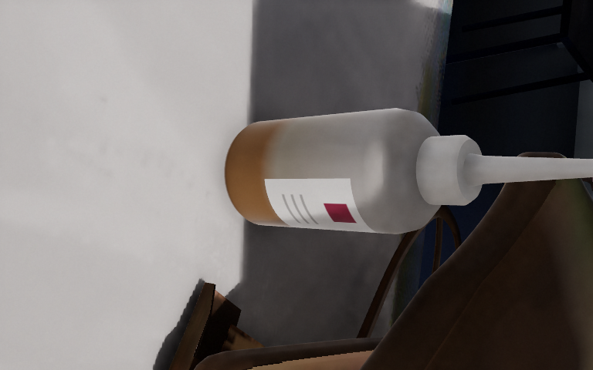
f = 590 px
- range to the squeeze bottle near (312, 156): 10.2 in
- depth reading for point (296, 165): 10.4 in
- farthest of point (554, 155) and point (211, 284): point (554, 155)
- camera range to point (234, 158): 11.6 in
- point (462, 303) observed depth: 10.6 in
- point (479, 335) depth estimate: 10.3 in
